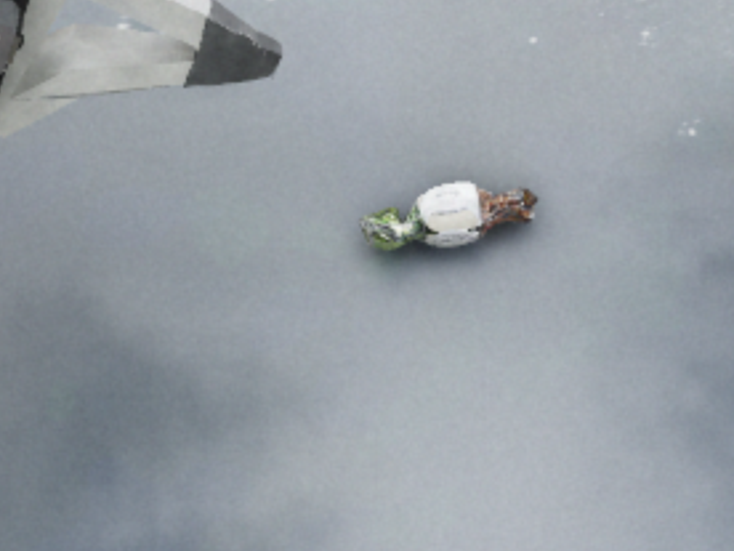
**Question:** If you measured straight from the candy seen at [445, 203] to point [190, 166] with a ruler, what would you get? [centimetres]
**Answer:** Around 9.9 cm.

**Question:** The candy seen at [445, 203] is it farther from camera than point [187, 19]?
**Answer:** Yes.

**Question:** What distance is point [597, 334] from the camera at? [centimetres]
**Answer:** 51.3 cm.

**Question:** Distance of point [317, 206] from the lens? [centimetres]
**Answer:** Around 55.0 cm.

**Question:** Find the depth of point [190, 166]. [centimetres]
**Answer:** 56.3 cm.

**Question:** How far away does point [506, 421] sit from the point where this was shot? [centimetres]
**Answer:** Around 49.3 cm.

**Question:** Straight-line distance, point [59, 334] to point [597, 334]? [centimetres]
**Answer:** 18.3 cm

